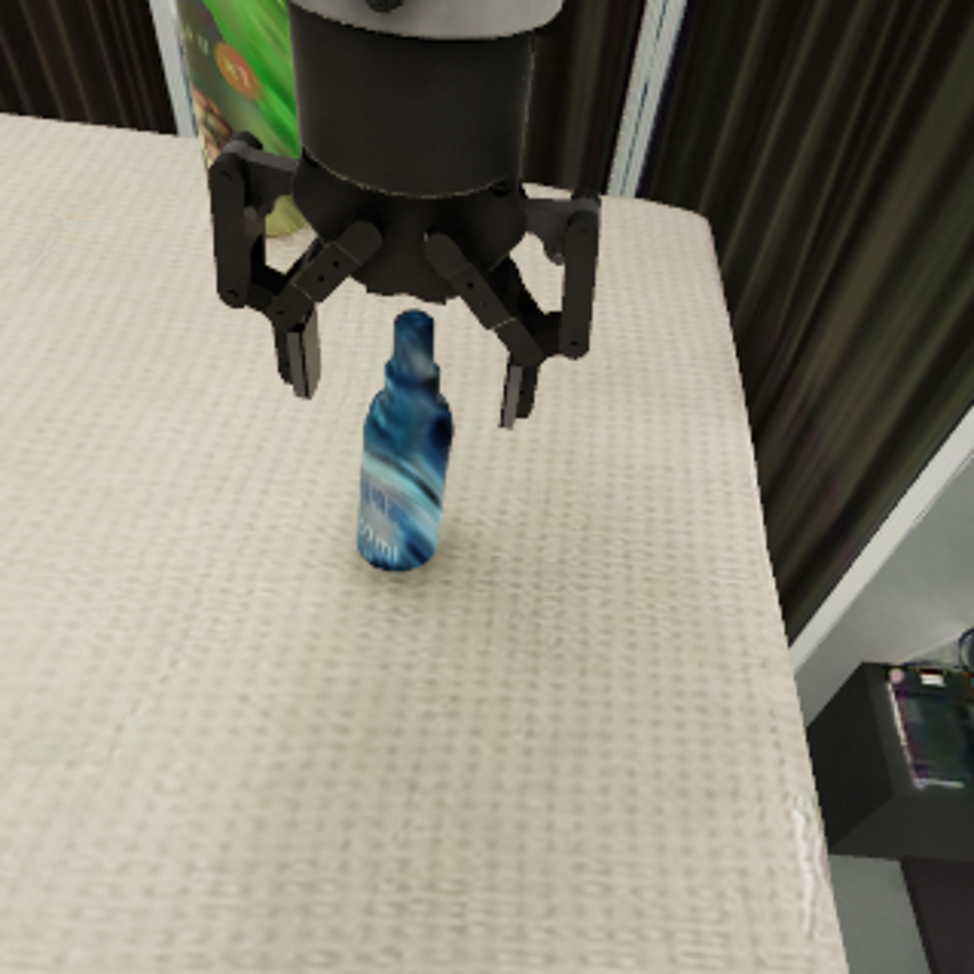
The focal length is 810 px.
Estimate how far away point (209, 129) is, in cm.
52.9
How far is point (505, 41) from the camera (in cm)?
23.1
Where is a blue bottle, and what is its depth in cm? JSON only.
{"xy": [404, 499], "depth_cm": 37.6}
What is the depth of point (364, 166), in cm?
24.8
